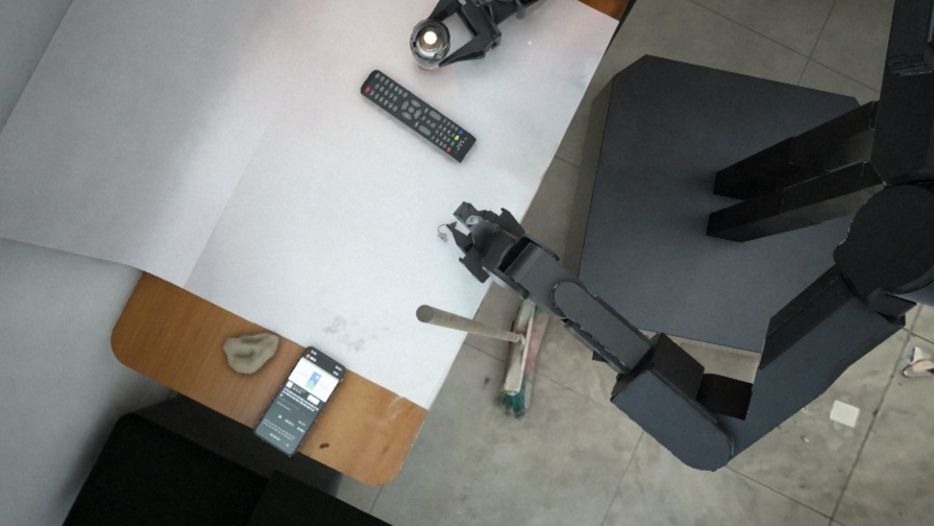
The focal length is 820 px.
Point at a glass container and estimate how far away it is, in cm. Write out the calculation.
Pixel: (429, 64)
Edges: (410, 34), (448, 53)
Size in pixels = √((448 - 410)² + (53 - 34)²) = 42 px
Physical size ≈ 6.3 cm
Depth = focal length · physical size / size in pixels = 820 · 6.3 / 42 = 123.0 cm
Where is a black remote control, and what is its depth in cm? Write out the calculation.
Pixel: (443, 138)
Edges: (365, 79), (469, 151)
Size in pixels = √((469 - 365)² + (151 - 79)²) = 126 px
Physical size ≈ 19.8 cm
Depth = focal length · physical size / size in pixels = 820 · 19.8 / 126 = 128.9 cm
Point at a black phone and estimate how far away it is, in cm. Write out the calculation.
Pixel: (278, 432)
Edges: (271, 445), (328, 356)
Size in pixels = √((328 - 271)² + (445 - 356)²) = 106 px
Physical size ≈ 16.1 cm
Depth = focal length · physical size / size in pixels = 820 · 16.1 / 106 = 124.5 cm
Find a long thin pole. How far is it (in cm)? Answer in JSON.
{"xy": [531, 337], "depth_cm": 198.1}
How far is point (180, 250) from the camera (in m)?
1.275
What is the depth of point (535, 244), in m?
1.126
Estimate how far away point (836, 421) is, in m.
2.046
